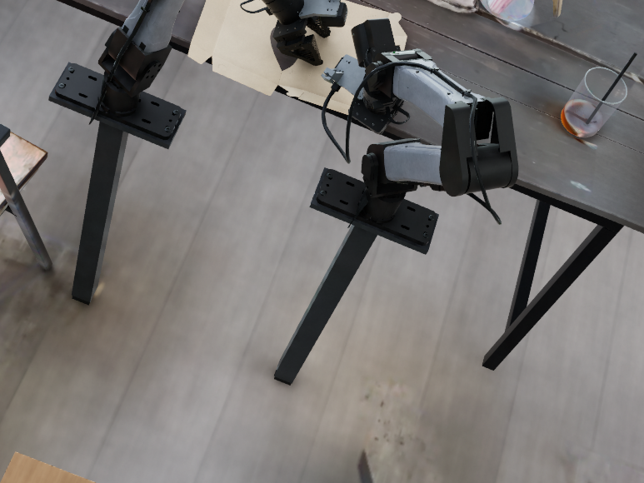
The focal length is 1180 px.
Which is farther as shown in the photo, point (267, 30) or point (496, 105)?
point (267, 30)

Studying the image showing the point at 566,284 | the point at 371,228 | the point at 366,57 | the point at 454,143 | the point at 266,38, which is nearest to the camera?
the point at 454,143

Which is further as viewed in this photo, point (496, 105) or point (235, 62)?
point (235, 62)

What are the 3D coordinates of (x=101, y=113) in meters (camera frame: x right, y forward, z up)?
(-0.359, 1.920, 0.208)

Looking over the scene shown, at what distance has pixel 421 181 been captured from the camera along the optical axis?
69.08 inches

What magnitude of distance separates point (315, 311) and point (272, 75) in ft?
1.512

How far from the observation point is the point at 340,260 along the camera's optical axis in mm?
2078

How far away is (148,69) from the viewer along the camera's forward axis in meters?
1.834

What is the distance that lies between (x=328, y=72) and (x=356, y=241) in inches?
11.49

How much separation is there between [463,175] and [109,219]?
2.895 ft

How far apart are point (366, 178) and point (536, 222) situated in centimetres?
94.1

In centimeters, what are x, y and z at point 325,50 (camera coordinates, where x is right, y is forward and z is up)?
(0.6, 213.8, 34.6)

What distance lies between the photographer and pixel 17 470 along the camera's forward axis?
1846mm

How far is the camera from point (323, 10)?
2.013 metres

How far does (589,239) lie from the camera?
7.262 ft

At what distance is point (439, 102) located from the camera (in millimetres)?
1666

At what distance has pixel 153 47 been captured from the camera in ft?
5.954

